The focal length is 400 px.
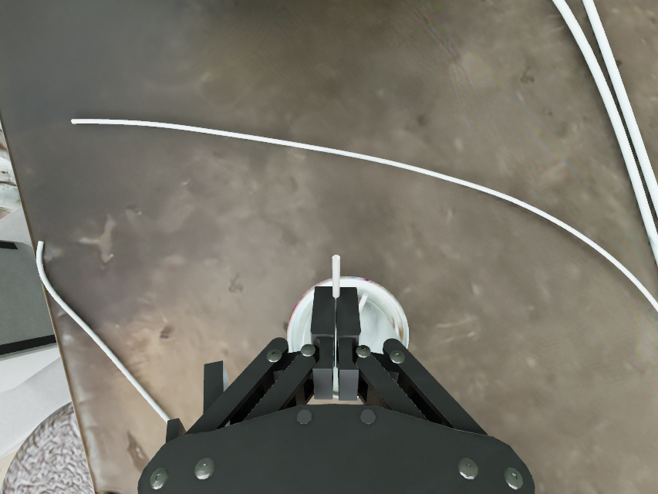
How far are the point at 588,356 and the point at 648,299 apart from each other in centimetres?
4.3

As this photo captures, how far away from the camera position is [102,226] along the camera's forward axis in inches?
8.87

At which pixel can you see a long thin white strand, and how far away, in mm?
[532,208], 217 mm

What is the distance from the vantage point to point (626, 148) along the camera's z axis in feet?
0.721

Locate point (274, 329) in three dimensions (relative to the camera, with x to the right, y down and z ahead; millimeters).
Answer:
(-30, 46, 220)

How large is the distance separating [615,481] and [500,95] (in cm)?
22.4

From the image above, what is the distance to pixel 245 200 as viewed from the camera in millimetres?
226

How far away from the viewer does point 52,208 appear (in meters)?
0.226

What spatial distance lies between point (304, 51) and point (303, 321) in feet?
0.513

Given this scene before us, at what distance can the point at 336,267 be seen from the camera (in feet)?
0.414

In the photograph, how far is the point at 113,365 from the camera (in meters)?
0.219

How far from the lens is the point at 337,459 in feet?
0.301

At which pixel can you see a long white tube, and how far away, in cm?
[640, 154], 22.3 cm

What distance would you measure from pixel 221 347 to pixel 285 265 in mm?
57

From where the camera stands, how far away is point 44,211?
226mm

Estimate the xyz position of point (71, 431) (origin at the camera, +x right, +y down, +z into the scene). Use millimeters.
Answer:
(-330, 236, 513)

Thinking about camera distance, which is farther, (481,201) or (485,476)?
(481,201)

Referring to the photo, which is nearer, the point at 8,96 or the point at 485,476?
the point at 485,476
